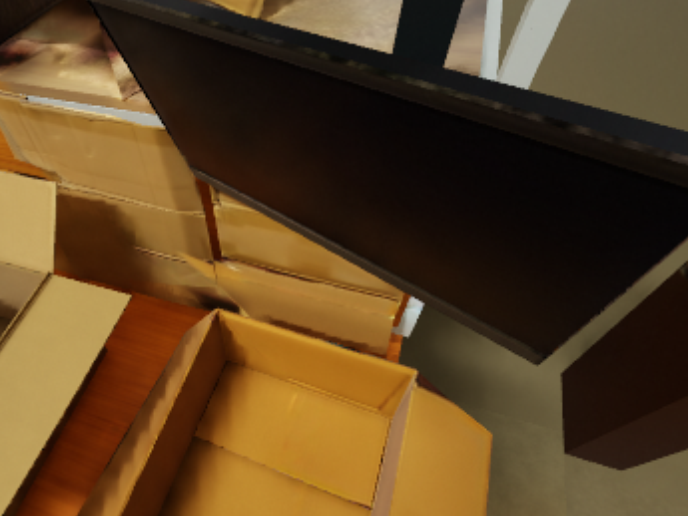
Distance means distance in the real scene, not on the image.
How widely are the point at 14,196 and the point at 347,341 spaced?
2.041ft

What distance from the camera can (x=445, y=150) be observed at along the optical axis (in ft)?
0.948

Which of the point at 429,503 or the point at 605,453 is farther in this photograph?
the point at 605,453

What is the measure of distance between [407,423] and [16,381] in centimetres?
51.7

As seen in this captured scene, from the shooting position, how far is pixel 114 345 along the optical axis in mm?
810

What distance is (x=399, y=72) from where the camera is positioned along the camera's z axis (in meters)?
0.259

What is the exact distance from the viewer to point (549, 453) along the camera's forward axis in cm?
164.9

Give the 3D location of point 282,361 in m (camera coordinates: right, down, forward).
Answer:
(-0.116, 0.180, 0.767)

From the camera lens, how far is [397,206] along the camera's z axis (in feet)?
1.221

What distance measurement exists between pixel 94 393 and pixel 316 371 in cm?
41.6

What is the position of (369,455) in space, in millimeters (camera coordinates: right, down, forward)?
(30, 322, 756)

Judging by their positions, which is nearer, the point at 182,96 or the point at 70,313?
the point at 182,96

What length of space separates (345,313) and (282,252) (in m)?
0.169

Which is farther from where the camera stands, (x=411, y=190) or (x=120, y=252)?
(x=120, y=252)

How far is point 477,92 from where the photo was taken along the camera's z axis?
0.246 metres

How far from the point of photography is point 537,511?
1538 mm

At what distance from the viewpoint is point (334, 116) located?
32.0cm
